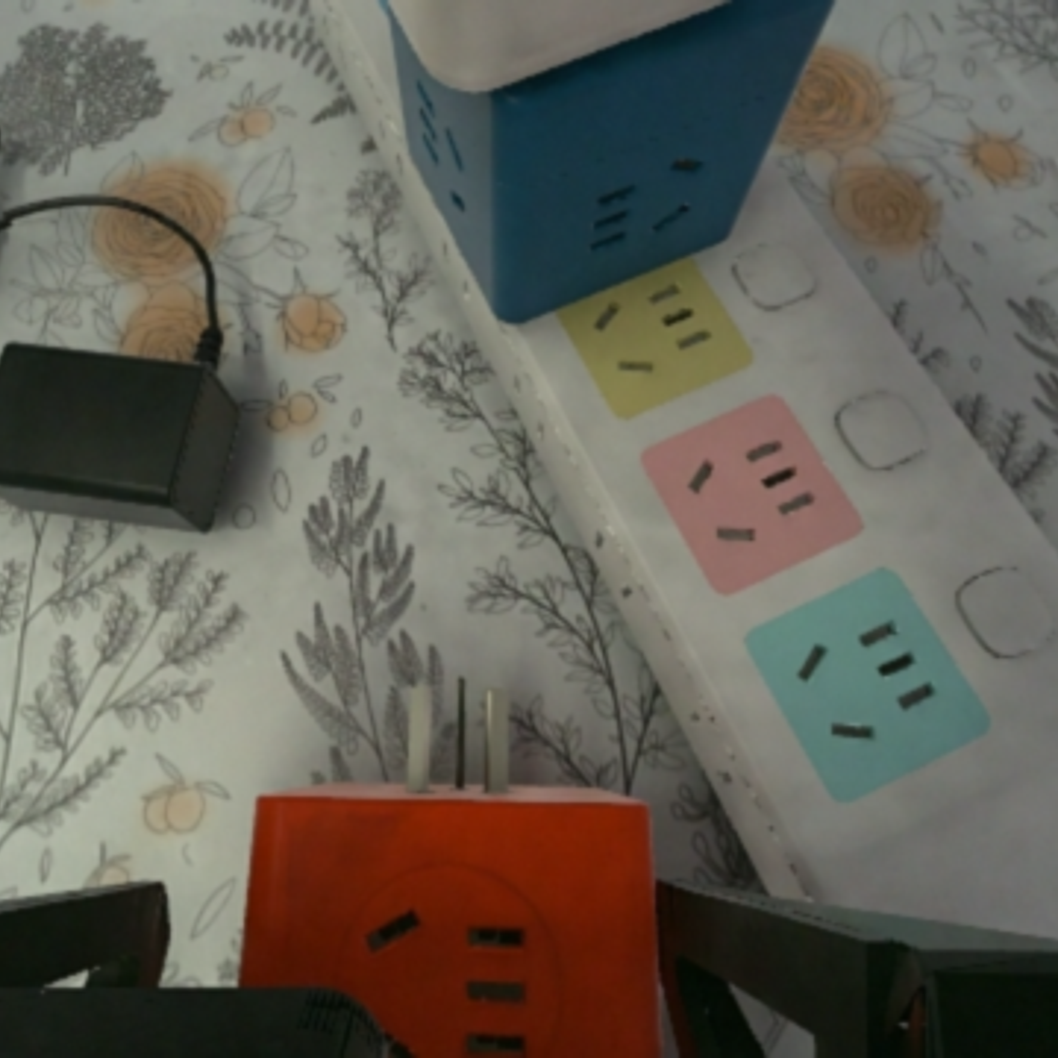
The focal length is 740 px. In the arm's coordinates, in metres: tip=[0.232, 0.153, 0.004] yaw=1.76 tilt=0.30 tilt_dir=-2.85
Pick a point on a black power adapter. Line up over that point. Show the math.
Black power adapter: at (30, 412)
Spot straight below the gripper: (425, 895)
Offset right in the picture ≈ -0.088 m
Offset up in the picture ≈ 0.101 m
Picture right, in the arm's axes = (cos(yaw), sin(yaw)) = (cos(1.76), sin(1.76)) = (-0.188, 0.982)
Picture up, in the arm's axes = (-sin(yaw), cos(yaw)) = (-0.982, -0.188)
Move = offset right * picture right + offset up * picture up = -0.088 * (-0.188, 0.982) + 0.101 * (-0.982, -0.188) = (-0.083, -0.105) m
New position = tip + move = (0.232, 0.153) + (-0.083, -0.105) = (0.149, 0.048) m
Length of the move = sqrt((-0.083)^2 + (-0.105)^2) = 0.134 m
Lined up before the move (within 0.02 m)? 0.134 >= 0.02, so no
